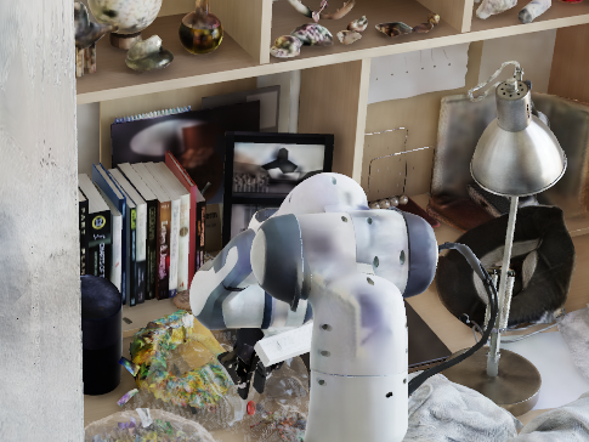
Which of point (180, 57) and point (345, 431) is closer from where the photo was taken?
point (345, 431)

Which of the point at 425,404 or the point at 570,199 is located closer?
the point at 425,404

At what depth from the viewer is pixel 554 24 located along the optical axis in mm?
2905

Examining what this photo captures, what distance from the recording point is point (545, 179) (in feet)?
7.976

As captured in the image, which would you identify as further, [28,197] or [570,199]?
[570,199]

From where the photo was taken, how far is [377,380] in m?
1.785

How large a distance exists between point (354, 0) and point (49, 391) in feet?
3.384

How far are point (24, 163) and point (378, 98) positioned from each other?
1254 mm

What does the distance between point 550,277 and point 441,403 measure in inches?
20.37

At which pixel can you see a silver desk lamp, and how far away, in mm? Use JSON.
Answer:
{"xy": [524, 141], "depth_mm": 2407}

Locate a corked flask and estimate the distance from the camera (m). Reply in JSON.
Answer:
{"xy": [208, 32], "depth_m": 2.645}

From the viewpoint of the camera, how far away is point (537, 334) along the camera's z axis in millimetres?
2875

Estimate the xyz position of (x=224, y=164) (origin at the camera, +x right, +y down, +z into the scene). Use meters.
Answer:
(-0.133, -0.107, 2.993)

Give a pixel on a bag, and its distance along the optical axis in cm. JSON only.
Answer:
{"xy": [135, 434], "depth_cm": 245.2}

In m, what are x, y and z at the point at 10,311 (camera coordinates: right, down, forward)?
(-0.371, 0.118, 2.055)

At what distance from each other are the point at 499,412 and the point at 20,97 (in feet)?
3.328

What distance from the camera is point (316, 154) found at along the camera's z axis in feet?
9.471

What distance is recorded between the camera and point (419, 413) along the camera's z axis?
2.494 m

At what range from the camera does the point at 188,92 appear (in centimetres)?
291.8

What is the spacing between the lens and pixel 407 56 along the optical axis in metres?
3.080
